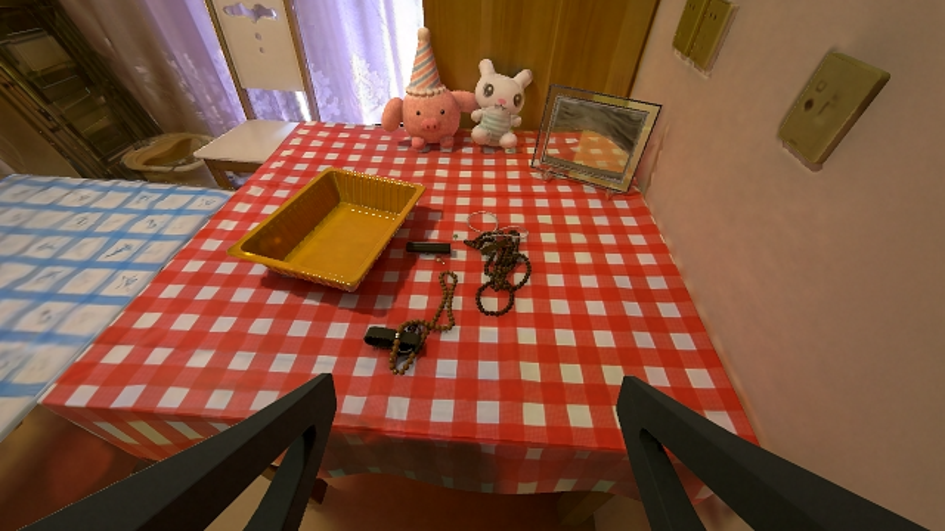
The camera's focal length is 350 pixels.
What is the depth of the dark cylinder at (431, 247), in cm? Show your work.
True span ~ 7.5 cm
Edge pixels: (406, 247), (451, 247)
Apparent span = 451 - 406 = 45 px
Distance = focal length * true span / apparent span = 350 * 7.5 / 45 = 58.3 cm
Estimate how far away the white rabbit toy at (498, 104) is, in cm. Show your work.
True span ~ 10.6 cm
Edge pixels: (475, 99), (520, 110)
Apparent span = sqrt((520 - 475)**2 + (110 - 99)**2) = 46 px
Distance = focal length * true span / apparent span = 350 * 10.6 / 46 = 80.7 cm
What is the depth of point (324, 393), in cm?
10.1
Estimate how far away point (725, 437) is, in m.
0.07
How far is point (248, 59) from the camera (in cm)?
150.5
